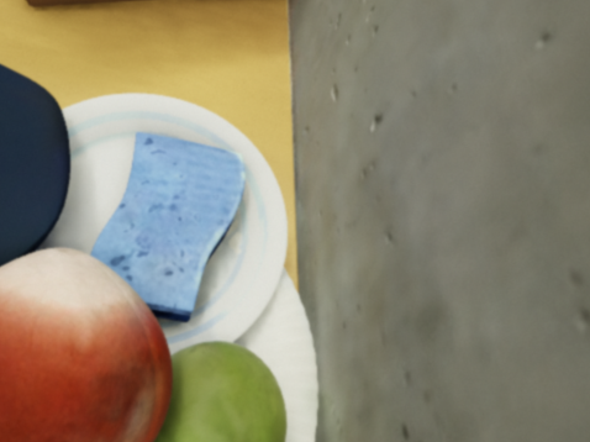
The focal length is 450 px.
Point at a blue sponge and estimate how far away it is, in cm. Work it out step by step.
Position in the image: (189, 211)
Endpoints: (119, 204), (219, 243)
Apparent size = sqrt((219 - 119)^2 + (243 - 204)^2) = 107 px
Real size: about 5.8 cm
Distance = focal length * real size / apparent size = 450 * 5.8 / 107 = 24.4 cm
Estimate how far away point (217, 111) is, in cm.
37.2
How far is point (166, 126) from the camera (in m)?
0.293
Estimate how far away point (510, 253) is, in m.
0.129
